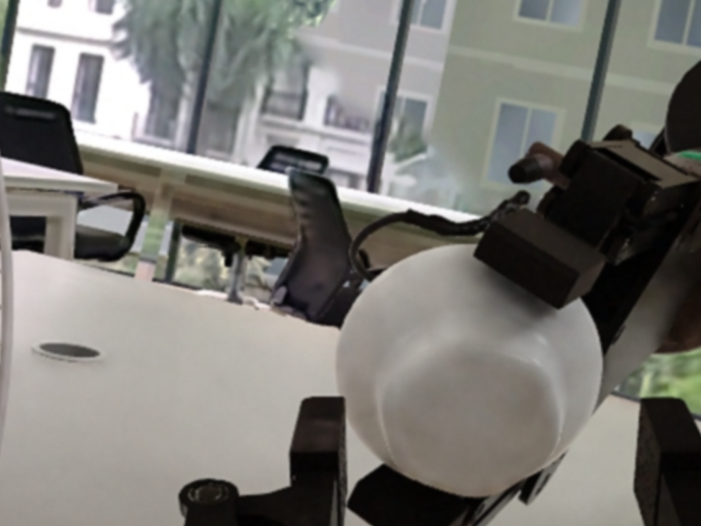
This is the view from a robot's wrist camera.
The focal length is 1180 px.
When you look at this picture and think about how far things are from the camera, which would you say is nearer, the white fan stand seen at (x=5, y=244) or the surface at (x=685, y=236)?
The surface at (x=685, y=236)
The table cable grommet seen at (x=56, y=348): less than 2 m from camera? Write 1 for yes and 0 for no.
1
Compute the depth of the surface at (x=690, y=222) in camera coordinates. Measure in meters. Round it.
0.25 m
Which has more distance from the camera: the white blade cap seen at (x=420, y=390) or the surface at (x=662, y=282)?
The surface at (x=662, y=282)
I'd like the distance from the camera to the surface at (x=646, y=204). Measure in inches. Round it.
8 in
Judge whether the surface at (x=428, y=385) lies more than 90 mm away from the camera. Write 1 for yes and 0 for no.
1
